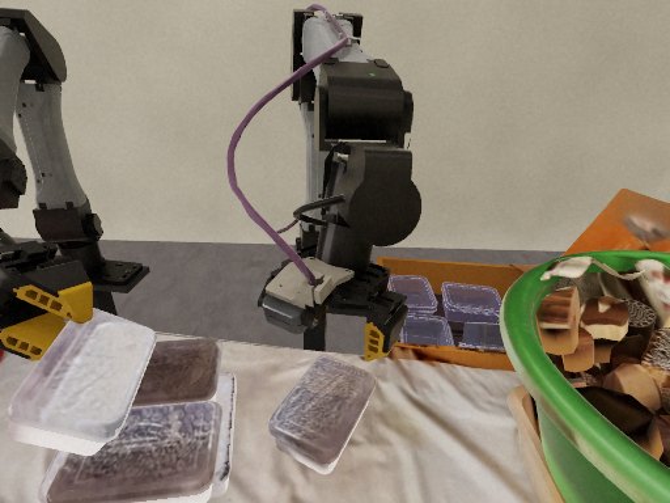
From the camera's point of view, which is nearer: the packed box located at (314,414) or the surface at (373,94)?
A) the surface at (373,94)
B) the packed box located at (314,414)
A
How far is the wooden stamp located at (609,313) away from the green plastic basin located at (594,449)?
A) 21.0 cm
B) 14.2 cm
A
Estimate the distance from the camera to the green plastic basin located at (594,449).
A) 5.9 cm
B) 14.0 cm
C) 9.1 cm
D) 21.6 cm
D
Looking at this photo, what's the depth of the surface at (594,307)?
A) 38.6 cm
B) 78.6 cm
A
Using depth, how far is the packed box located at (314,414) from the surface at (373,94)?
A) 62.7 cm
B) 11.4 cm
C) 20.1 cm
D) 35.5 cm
D
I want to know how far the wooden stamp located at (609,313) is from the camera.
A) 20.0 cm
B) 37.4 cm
B
